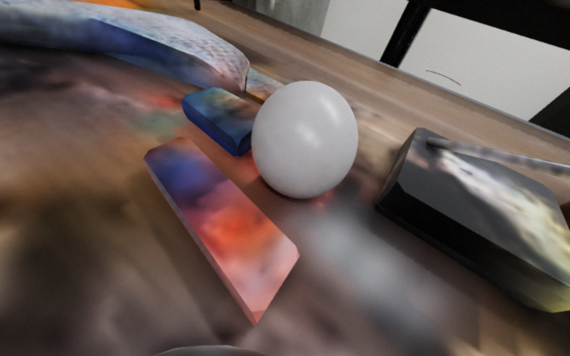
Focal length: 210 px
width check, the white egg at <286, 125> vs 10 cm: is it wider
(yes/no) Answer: No
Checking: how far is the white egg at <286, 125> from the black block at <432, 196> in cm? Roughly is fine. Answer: 7
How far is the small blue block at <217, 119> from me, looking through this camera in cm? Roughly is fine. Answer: 10
